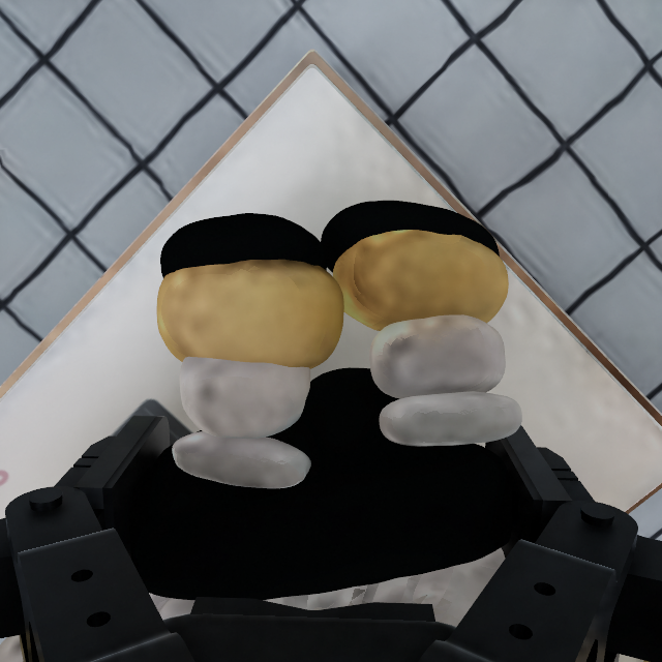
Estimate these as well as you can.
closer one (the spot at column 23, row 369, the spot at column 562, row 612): spot at column 562, row 612
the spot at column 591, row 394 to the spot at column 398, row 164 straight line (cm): 9.1
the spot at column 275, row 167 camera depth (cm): 18.1
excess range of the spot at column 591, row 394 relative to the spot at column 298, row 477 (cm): 8.6
